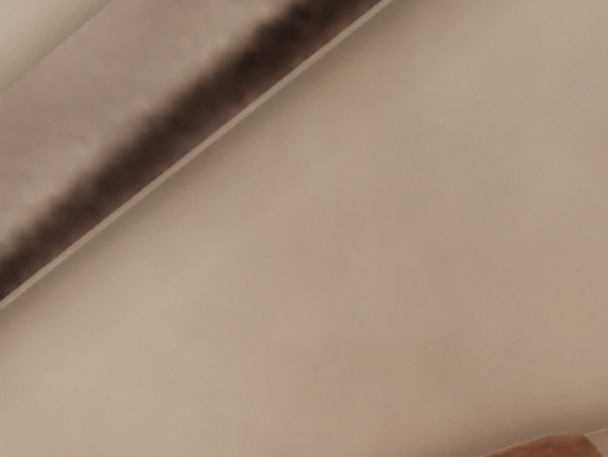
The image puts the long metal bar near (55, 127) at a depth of 7.4 centimeters.
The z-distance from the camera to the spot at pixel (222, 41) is 7.4 centimeters.
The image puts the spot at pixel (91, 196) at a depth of 7.4 centimeters.
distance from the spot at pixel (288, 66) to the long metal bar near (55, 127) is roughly 2.7 centimeters
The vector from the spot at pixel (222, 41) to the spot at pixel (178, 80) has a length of 0.6 centimeters.
